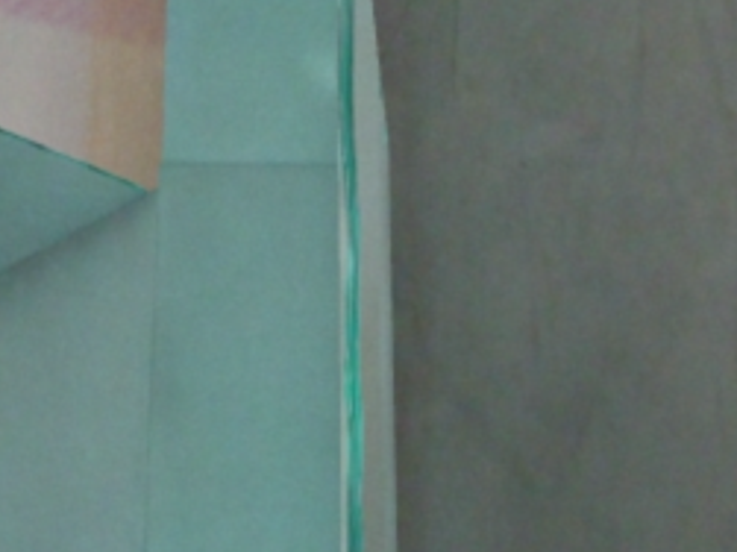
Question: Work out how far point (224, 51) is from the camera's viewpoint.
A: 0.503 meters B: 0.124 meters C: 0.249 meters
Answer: C: 0.249 meters

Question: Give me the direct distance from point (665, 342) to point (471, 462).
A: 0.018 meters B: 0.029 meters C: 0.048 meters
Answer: C: 0.048 meters

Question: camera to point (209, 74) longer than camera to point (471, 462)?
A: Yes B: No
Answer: A: Yes

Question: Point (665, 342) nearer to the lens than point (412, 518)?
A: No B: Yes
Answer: B: Yes

